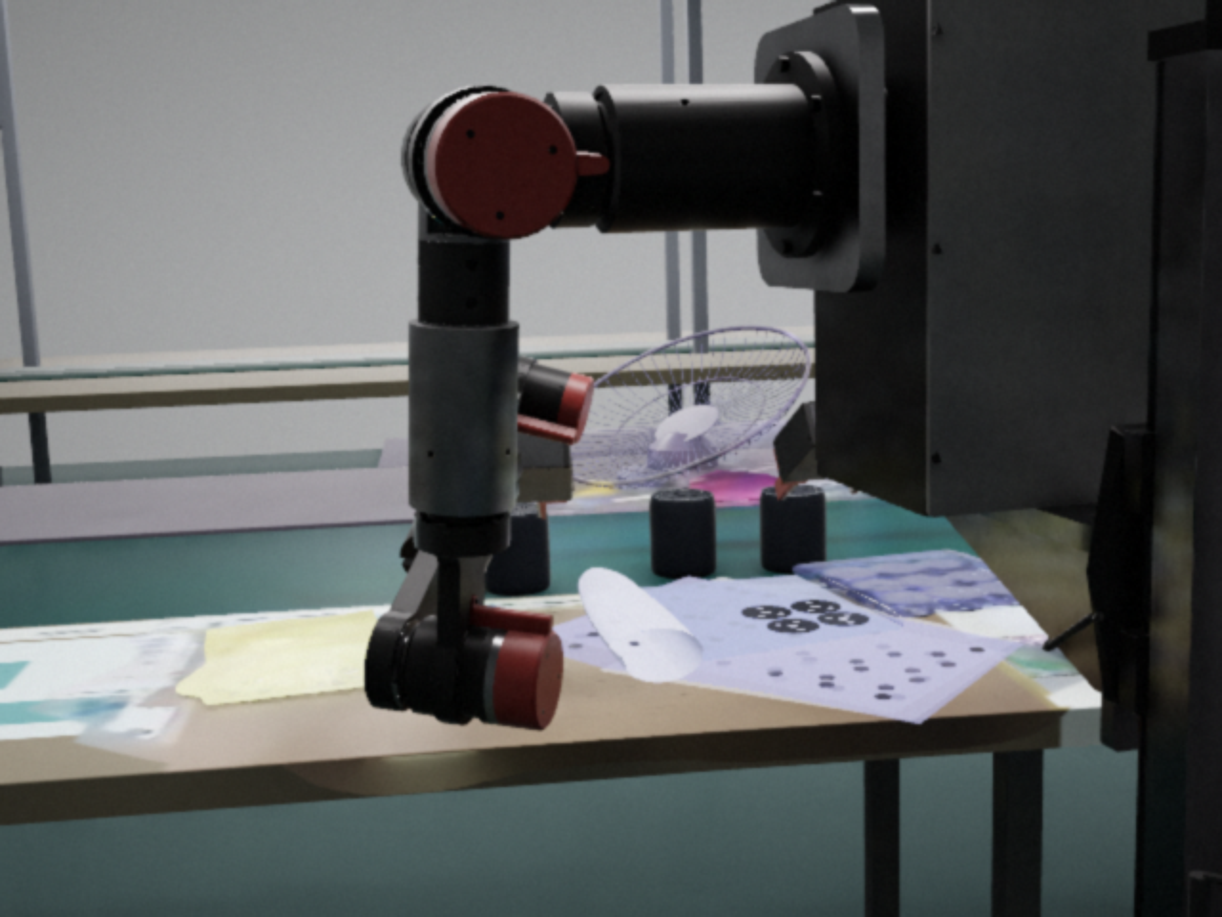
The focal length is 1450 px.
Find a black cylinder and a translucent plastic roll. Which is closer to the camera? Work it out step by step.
Black cylinder: at (680, 522), depth ≈ 150.6 cm
Translucent plastic roll: at (653, 656), depth ≈ 122.2 cm
Compare the depths: 122.2 < 150.6
Closer: translucent plastic roll
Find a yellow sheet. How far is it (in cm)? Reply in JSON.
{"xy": [247, 654], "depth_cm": 126.9}
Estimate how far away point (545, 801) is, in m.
2.861
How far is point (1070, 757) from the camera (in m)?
3.003
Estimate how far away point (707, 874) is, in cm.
251.9
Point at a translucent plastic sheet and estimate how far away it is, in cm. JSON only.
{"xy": [911, 682], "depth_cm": 113.3}
